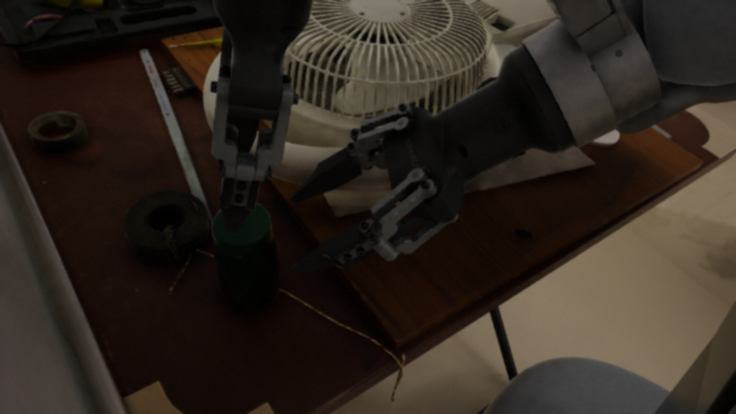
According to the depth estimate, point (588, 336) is 132.6 cm from the camera.
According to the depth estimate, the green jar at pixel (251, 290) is 40.0 cm from the camera.
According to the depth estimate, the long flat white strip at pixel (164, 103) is 59.2 cm from the camera.
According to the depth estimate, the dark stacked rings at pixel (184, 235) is 44.9 cm from the camera.
